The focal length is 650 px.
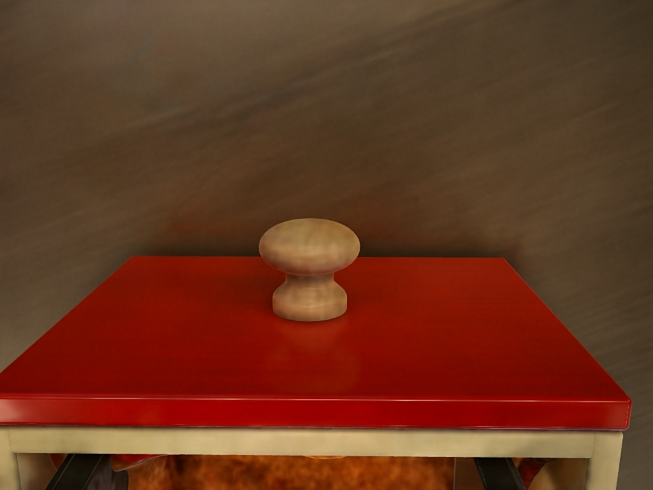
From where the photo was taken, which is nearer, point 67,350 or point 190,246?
point 67,350

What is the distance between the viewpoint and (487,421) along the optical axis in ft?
0.367

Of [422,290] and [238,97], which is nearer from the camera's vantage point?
[422,290]

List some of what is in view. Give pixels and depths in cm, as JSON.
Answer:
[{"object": "wooden box", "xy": [274, 326], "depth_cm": 14.2}]

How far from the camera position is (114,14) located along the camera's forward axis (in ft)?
0.618

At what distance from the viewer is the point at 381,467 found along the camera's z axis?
14.3cm

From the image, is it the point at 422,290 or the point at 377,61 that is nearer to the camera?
the point at 422,290

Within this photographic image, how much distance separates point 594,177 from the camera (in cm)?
19.8

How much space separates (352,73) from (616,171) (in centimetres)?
8.6

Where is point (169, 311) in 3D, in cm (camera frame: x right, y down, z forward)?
(-3.7, 1.6, 15.1)

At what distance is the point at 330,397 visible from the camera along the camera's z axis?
0.112 m

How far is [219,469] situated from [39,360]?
0.152ft

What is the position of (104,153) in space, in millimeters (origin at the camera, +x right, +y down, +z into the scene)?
(-68, -28, 199)

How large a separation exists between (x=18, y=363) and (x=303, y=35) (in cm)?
11.8

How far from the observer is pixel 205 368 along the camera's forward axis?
0.400 ft

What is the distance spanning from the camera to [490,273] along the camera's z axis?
7.09 inches

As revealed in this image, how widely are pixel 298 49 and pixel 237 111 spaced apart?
1.01 inches

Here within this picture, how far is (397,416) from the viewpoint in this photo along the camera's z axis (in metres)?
0.112
